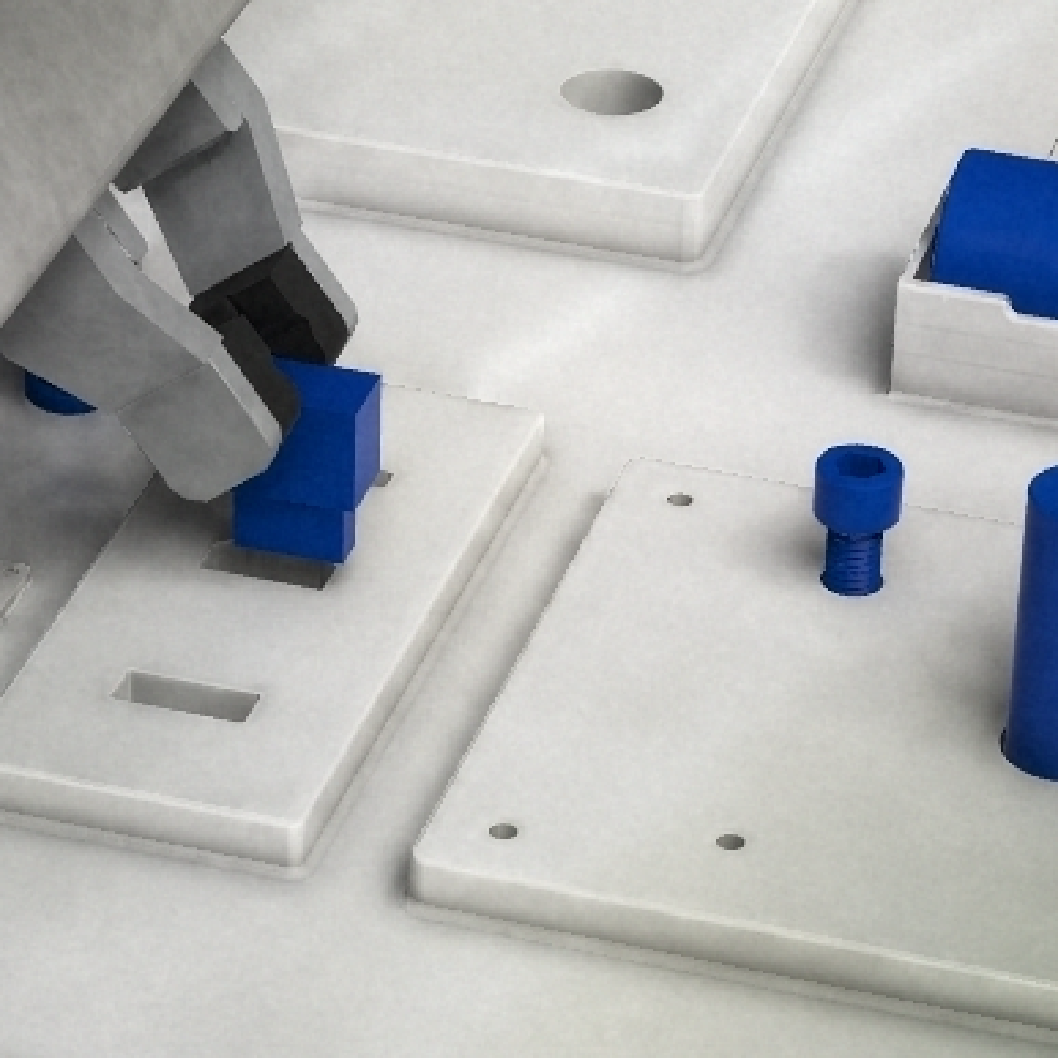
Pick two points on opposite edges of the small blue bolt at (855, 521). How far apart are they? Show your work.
Real size ≈ 2.2 cm
Endpoints: (849, 595), (862, 443)
Size in the image = sqrt((862 - 849)^2 + (595 - 443)^2) = 153 px
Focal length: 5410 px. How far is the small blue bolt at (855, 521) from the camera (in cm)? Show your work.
Distance from the camera = focal length * real size / size in the image = 5410 * 2.2 / 153 = 77.8 cm
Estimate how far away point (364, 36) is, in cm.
91.4
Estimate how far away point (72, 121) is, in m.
0.718
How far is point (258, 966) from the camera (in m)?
0.708
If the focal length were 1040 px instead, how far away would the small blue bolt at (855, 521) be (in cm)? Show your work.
Distance from the camera = focal length * real size / size in the image = 1040 * 2.2 / 153 = 15.0 cm
